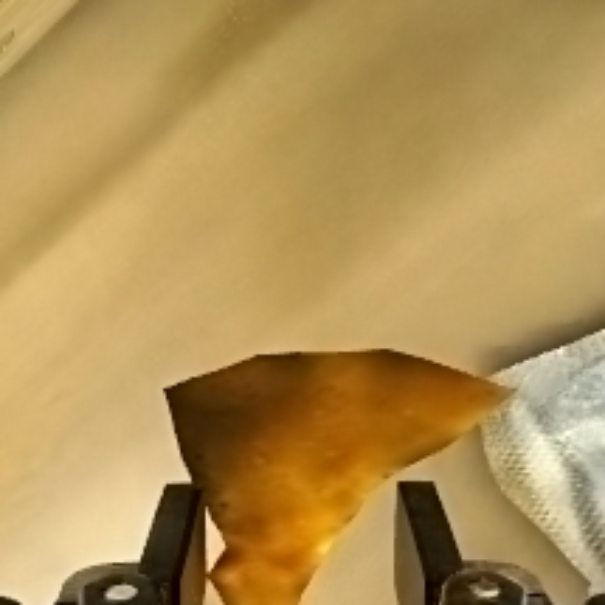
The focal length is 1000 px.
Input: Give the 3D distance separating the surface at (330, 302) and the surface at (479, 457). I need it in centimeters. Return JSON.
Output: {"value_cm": 6.2}
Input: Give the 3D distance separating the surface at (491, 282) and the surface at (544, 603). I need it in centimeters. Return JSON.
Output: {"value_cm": 13.1}
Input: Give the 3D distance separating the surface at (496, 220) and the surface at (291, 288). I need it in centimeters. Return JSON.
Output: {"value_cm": 5.5}
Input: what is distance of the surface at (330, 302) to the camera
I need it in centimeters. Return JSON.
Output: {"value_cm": 26.4}
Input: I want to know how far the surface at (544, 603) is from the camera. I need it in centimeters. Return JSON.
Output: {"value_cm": 14.2}
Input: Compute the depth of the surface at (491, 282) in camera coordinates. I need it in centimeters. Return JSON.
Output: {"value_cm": 26.3}
